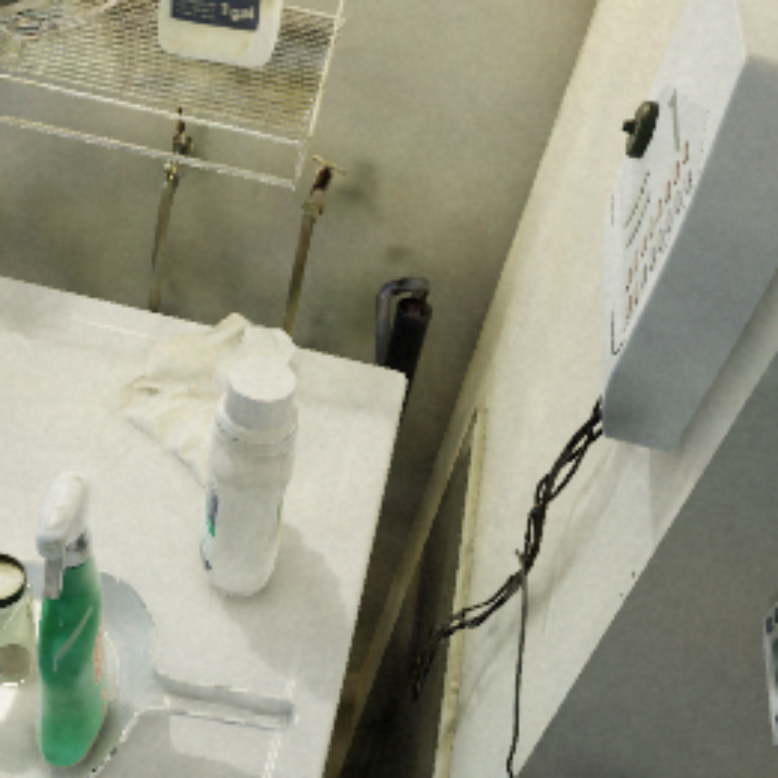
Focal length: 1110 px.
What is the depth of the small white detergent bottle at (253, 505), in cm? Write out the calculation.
Physical size ≈ 7.5 cm
Edge pixels: (203, 499), (282, 509)
Apparent size = sqrt((282 - 203)^2 + (509 - 499)^2) = 80 px
Distance from the camera = focal length * physical size / apparent size = 1110 * 7.5 / 80 = 104.1 cm
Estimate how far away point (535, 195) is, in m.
1.388
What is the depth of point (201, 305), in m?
1.665
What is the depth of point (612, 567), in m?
0.641
